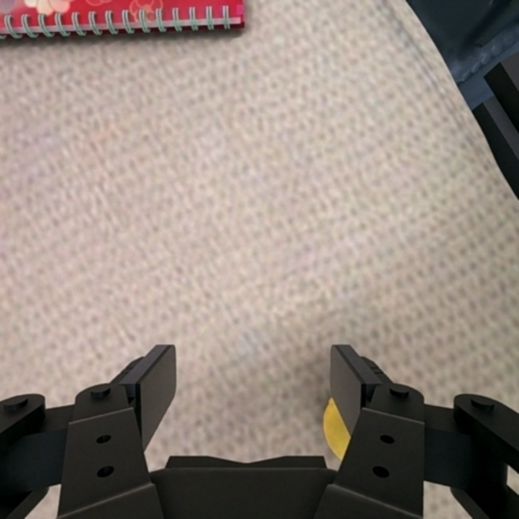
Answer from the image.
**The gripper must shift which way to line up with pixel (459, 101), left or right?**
Right

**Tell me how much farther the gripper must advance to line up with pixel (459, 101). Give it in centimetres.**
Roughly 10.0 centimetres

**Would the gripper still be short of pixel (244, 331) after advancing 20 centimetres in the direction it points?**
No

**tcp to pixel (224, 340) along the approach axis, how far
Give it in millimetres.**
Roughly 74 millimetres

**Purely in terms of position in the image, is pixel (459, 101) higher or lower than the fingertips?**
Higher

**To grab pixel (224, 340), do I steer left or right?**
Left

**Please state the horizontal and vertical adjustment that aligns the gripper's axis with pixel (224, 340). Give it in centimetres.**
Left 2.0 centimetres, then down 1.4 centimetres

